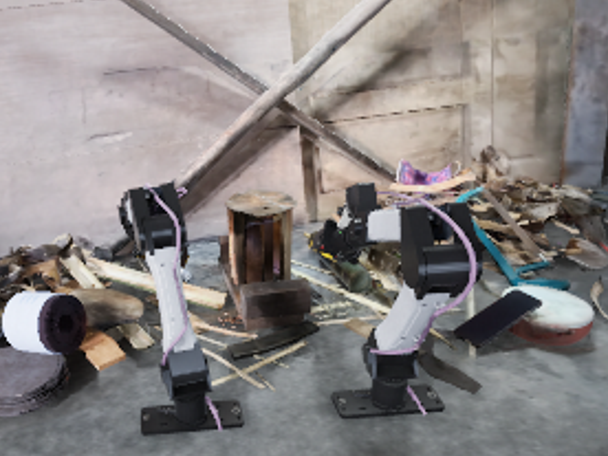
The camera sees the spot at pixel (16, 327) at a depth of 97 cm.
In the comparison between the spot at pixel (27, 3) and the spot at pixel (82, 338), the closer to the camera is the spot at pixel (82, 338).
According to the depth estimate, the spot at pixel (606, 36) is 219 cm from the camera.
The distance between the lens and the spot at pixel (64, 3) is 149 cm.
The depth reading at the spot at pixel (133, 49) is 158 cm.
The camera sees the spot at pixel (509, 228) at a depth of 173 cm.
